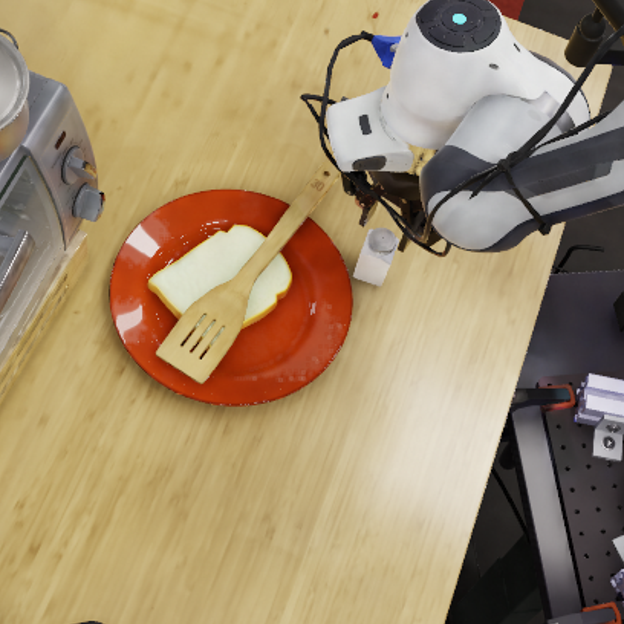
How far into the scene is the wooden spatula seen at 224,299, counting from the camera (meters)? Round it. Leave out the unit.
Answer:
1.4
How far into the scene is the white bread slice seen at 207,257, counting from the camera (meters)? Round it. Leave out the unit.
Answer:
1.4
How far into the scene is point 285,291, counting from the camera (meters)? Round it. Leave out the unit.
Answer:
1.4
How far into the scene is point 173,433, counting from the camera (meters)? Round it. Leave out the unit.
Answer:
1.4
